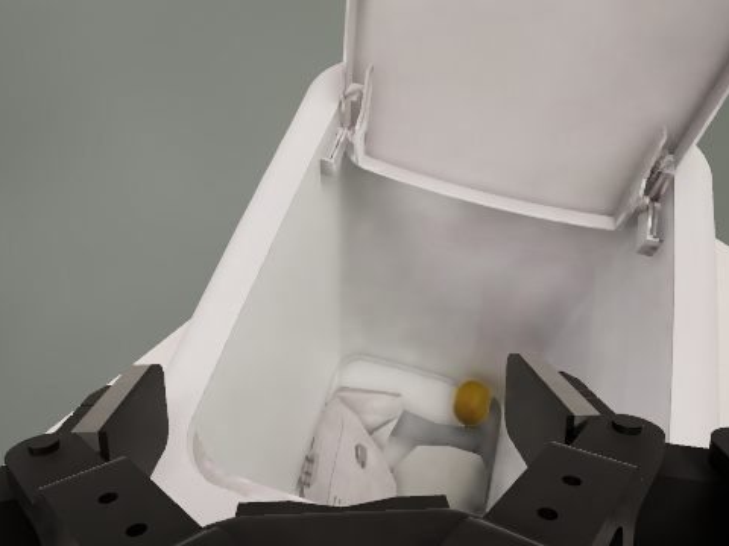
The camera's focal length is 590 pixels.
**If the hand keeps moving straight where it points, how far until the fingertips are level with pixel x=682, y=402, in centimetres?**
4.3

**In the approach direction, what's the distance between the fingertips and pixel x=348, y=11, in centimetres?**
11.9

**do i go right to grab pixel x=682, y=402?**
Yes

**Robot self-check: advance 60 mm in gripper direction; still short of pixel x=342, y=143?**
Yes

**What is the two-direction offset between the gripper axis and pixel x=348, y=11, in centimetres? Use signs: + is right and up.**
0.7, 11.5

